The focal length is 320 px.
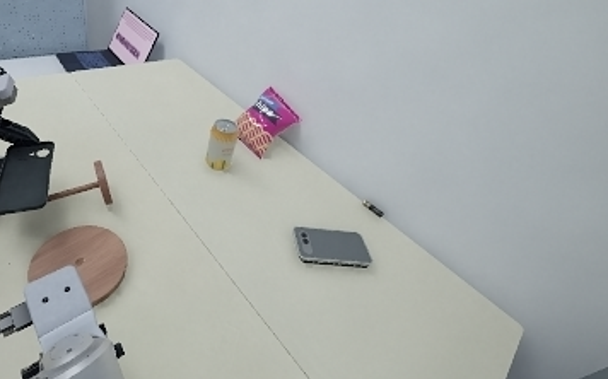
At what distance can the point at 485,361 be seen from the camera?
666mm

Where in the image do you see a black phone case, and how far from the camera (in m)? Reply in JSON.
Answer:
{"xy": [11, 188], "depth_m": 0.398}

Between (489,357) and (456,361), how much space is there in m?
0.066

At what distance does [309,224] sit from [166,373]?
39.2cm

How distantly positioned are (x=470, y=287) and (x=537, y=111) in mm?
362

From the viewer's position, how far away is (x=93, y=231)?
19.59 inches

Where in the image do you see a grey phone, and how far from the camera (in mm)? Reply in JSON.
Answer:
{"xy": [304, 239], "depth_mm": 669}

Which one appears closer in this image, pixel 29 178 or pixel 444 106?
pixel 29 178

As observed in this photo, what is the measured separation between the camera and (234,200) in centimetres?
69.7

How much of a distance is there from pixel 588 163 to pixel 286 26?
0.612m

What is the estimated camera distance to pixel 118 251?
0.495m

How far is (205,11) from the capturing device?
921 mm

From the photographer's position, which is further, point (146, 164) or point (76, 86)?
point (76, 86)

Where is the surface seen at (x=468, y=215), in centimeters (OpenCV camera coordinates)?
(28.2, 3.6, 72.6)

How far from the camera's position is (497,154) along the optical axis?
2.141 feet

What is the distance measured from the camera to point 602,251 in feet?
2.088

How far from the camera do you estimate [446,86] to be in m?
0.647

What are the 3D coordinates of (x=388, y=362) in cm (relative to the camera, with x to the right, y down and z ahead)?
(10.5, 25.5, 58.9)

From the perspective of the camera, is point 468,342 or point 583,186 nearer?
point 583,186
